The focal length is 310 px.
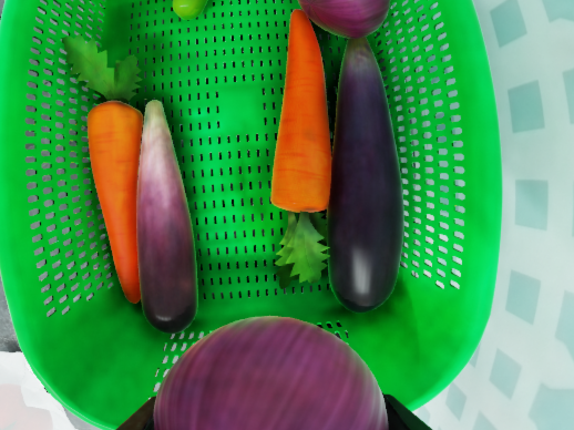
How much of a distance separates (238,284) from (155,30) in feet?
0.667

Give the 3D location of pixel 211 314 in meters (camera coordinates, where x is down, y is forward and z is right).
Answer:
(0.074, 0.220, -0.056)

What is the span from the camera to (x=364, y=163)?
0.581 feet

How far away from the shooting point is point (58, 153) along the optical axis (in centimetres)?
14.6

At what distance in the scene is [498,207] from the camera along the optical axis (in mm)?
136

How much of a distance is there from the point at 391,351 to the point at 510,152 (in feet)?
0.502

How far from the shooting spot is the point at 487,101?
0.131 meters

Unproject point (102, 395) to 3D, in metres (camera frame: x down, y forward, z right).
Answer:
(0.104, 0.137, -0.105)

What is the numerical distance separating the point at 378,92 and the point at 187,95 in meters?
0.130

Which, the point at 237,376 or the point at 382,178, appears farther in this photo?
the point at 382,178

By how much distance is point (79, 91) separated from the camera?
161 mm

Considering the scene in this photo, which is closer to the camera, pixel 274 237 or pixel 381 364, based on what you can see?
pixel 381 364

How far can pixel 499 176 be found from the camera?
13.5 cm

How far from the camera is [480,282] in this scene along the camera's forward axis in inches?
5.56

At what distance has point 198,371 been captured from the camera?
65 mm

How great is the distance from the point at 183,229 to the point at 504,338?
23.4 cm

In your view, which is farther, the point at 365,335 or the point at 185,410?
the point at 365,335

